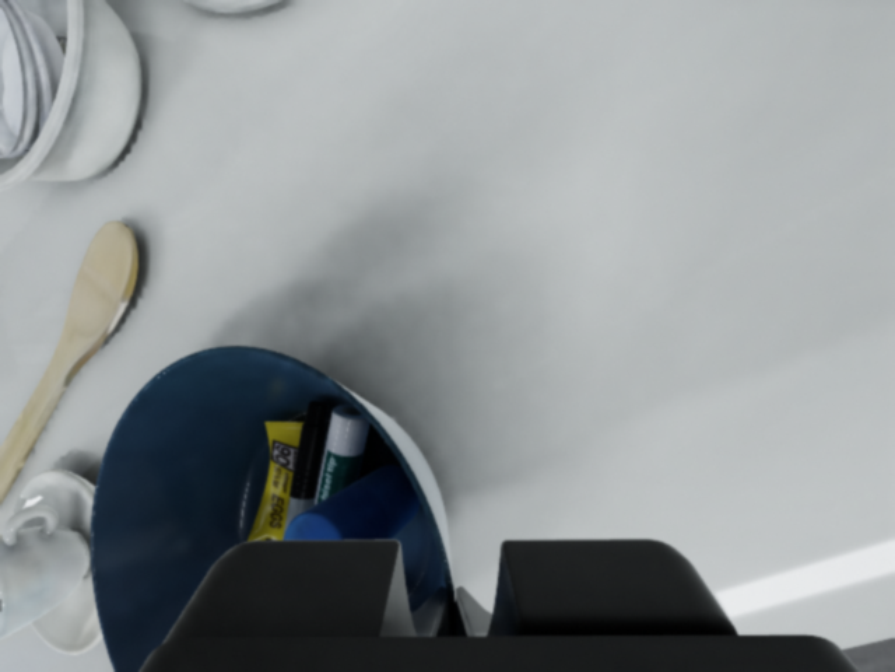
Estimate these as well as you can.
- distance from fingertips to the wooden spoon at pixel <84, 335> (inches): 12.0
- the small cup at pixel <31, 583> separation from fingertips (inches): 10.8
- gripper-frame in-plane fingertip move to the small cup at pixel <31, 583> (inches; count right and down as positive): (-9.7, 3.4)
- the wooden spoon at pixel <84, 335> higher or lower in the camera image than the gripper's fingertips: higher
